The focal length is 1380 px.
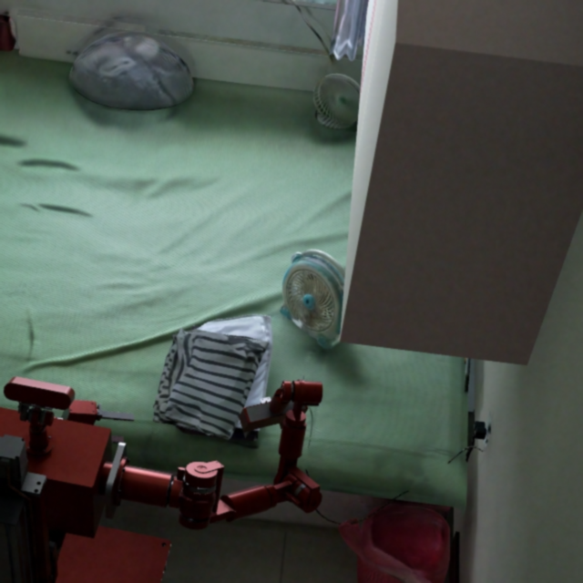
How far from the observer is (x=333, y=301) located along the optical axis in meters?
4.00

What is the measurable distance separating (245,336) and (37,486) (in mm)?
1082

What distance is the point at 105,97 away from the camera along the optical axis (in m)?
4.71

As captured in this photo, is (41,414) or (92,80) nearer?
(41,414)

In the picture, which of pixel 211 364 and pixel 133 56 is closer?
pixel 211 364

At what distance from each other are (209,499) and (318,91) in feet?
6.24

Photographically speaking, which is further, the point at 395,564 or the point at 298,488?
the point at 395,564

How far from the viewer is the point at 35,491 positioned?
2993 millimetres

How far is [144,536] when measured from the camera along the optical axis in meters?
3.89

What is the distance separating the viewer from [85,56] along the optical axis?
15.409 ft

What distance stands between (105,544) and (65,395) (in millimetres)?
900

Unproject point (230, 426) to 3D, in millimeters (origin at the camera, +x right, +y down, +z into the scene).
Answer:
(-169, 371, 3798)

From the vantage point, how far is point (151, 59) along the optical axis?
465.4 cm

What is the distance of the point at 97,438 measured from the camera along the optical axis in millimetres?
3249

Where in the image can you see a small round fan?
[344,98]

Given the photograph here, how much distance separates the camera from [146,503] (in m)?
3.26

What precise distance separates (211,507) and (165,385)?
24.45 inches

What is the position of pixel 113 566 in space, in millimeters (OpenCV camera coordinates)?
(-491, 758, 3819)

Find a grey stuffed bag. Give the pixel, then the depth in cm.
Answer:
[127,75], 466.1 cm
